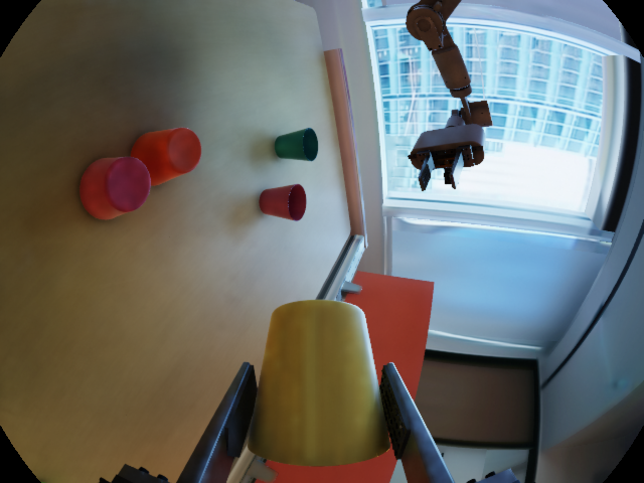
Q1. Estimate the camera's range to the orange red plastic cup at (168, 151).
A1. 23.3 cm.

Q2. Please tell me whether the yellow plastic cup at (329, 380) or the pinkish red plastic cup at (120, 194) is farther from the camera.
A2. The pinkish red plastic cup.

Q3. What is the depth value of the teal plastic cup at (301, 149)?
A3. 50.6 cm.

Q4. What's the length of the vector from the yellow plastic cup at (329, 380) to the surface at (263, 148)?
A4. 49.9 cm.

